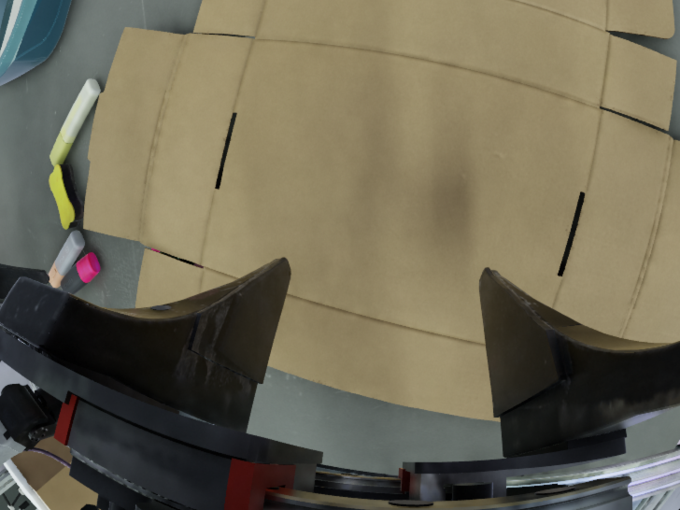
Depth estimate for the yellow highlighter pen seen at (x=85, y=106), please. ~0.269 m
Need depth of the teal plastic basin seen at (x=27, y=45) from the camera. ~0.234 m
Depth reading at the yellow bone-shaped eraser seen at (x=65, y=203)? ~0.301 m
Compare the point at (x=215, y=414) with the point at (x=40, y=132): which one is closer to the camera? The point at (x=215, y=414)
